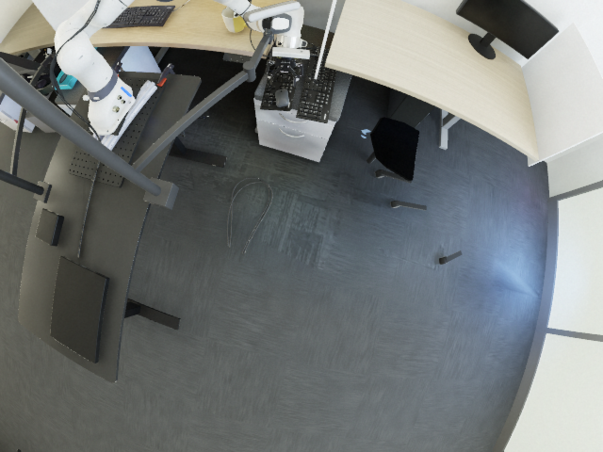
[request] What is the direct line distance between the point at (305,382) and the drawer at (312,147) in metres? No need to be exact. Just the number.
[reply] 1.4
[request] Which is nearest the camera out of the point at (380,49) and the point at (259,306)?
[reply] point at (380,49)
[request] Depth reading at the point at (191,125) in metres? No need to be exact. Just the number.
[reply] 1.6
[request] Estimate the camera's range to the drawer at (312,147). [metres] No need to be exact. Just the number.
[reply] 1.4
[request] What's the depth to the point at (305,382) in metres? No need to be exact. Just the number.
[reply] 1.4
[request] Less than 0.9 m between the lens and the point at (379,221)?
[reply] no
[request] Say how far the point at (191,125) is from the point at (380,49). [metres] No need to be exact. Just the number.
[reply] 1.2
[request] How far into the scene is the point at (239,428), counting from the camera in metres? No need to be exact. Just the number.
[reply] 1.3
